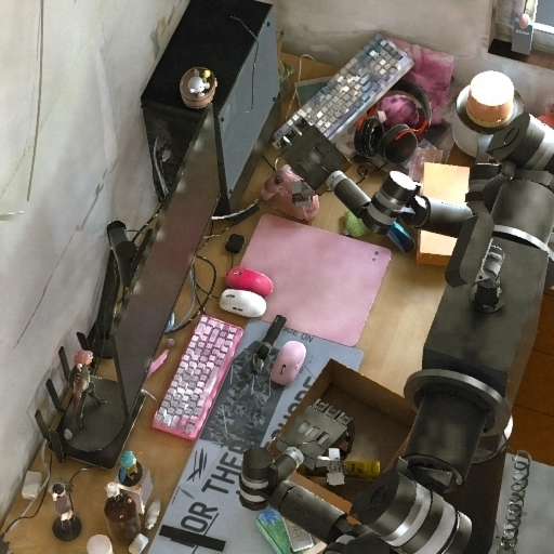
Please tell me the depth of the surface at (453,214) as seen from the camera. 440 cm.
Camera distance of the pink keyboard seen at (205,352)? 466 cm.
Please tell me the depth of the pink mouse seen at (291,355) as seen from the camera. 463 cm.
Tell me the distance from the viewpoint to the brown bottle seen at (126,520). 434 cm.
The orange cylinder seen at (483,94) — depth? 479 cm.
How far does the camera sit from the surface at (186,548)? 442 cm.
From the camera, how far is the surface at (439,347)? 378 cm.
